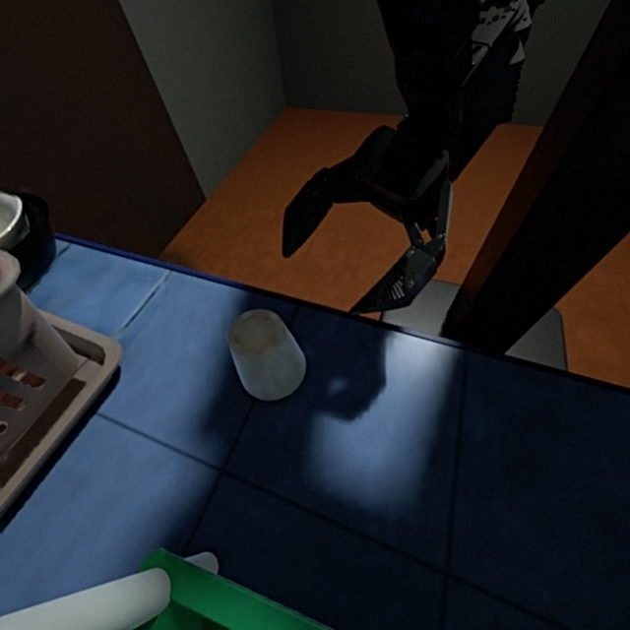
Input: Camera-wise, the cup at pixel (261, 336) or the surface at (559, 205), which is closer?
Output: the cup at pixel (261, 336)
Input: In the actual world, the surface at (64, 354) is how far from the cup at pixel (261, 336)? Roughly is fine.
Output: about 20 centimetres
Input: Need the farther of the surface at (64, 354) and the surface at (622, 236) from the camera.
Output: the surface at (622, 236)
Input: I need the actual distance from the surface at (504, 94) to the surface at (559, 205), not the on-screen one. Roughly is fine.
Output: about 31 centimetres
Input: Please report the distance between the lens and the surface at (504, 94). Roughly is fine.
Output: about 25 centimetres
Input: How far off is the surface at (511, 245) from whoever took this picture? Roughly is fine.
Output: about 55 centimetres
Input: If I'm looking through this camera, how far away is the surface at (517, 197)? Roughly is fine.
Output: about 57 centimetres
